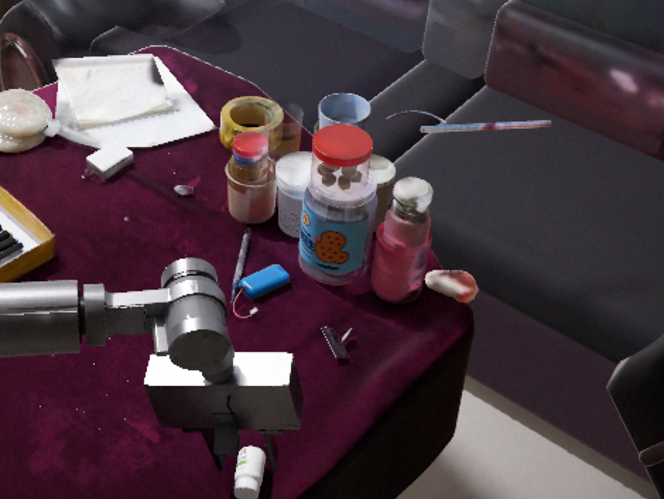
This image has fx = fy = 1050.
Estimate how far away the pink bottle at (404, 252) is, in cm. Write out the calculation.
Actual size ~ 7.4 cm
Edges: (376, 248), (428, 257)
Apparent size = sqrt((428 - 376)**2 + (257 - 248)**2) = 53 px
Depth = focal length * actual size / apparent size = 1050 * 7.4 / 53 = 146.6 cm
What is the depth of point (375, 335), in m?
1.50
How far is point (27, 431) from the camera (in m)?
1.37
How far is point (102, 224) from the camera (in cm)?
168.4
